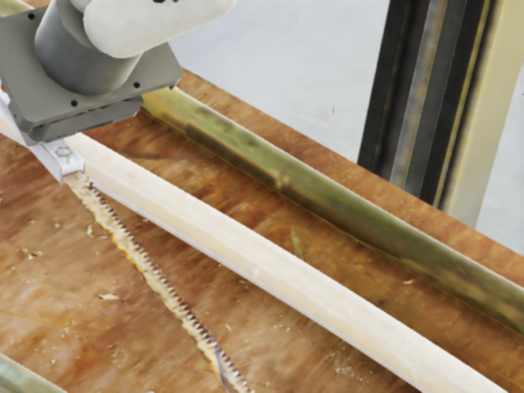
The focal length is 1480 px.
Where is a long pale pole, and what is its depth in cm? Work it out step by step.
Pixel: (145, 186)
Endpoints: (268, 292), (292, 254)
Apparent span = √((292 - 268)² + (292 - 254)²) = 45 px
Actual span ≈ 2.8 cm
Depth = focal length × actual span / apparent span = 1480 × 2.8 / 45 = 92.1 cm
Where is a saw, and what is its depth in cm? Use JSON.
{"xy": [65, 155], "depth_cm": 88.5}
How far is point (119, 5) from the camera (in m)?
0.754
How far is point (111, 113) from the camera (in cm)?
83.7
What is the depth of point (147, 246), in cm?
96.3
